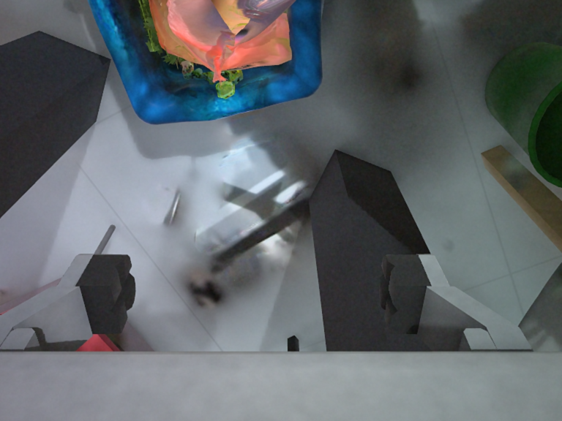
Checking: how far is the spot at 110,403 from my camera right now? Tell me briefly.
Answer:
Approximately 8.5 centimetres.
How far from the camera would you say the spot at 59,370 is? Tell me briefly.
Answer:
Depth: 9.1 centimetres.
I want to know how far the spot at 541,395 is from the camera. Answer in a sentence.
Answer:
It's roughly 8.6 centimetres from the lens.
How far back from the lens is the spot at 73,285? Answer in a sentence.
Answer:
The spot at 73,285 sits about 12.7 centimetres away.
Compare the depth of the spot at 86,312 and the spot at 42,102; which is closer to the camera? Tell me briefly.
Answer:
The spot at 86,312, I think.
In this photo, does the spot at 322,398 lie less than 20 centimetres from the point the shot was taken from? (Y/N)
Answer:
Y
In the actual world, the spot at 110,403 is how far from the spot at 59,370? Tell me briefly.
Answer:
approx 1.4 centimetres
